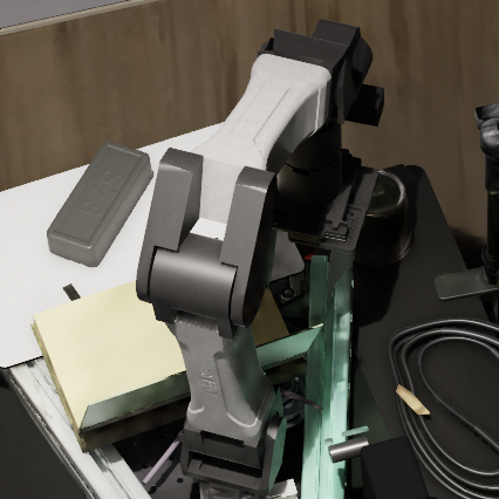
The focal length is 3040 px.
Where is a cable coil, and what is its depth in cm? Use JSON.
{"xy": [421, 452], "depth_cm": 277.0}
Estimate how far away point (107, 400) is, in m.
2.585
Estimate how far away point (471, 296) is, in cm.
287.6
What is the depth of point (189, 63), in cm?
327.7
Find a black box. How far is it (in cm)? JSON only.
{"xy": [390, 479], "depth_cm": 258.6}
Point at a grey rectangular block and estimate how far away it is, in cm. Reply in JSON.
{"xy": [110, 171], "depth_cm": 286.5}
